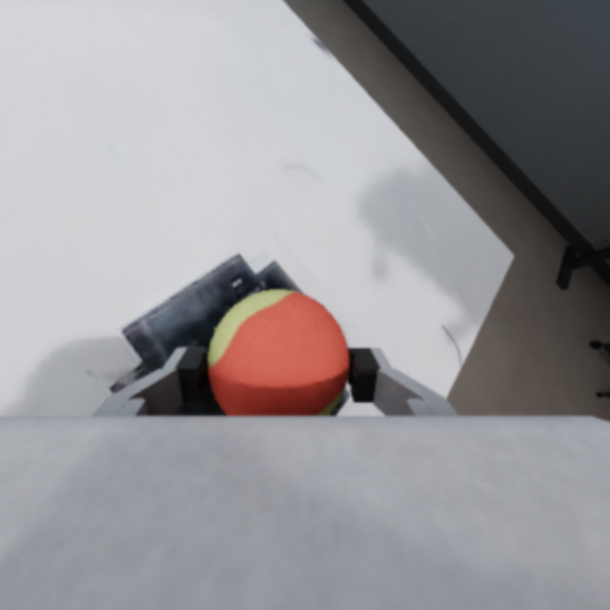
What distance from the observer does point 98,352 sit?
0.154 metres

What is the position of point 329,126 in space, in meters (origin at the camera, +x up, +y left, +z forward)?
(0.239, -0.030, 0.312)

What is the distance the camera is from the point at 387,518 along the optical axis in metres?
0.057

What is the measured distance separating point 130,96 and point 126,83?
0.054ft

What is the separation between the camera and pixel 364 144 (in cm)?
33.3

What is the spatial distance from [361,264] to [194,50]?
0.310 meters

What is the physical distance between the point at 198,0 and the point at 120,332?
0.430 meters

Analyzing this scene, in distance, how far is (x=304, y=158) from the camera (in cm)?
27.6

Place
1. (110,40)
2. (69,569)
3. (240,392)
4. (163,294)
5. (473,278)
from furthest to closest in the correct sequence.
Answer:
(473,278) > (110,40) > (163,294) > (240,392) > (69,569)

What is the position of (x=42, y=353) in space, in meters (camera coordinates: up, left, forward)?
(-0.026, 0.155, 0.142)

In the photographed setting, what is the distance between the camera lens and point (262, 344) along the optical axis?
97mm

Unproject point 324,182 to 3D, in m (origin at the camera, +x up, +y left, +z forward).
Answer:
(0.145, -0.020, 0.280)

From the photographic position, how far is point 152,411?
9.8cm

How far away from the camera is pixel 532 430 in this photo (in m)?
0.077

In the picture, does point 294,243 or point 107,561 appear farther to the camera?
point 294,243

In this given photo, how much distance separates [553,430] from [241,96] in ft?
1.177

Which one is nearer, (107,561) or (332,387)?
(107,561)

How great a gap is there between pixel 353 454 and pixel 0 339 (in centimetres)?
19.8

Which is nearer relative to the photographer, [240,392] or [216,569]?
[216,569]

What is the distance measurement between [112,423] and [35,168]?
215mm

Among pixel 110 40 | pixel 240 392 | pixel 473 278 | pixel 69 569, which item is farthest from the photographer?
pixel 473 278

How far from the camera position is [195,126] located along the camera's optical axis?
0.225m

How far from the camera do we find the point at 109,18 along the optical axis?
8.41 inches
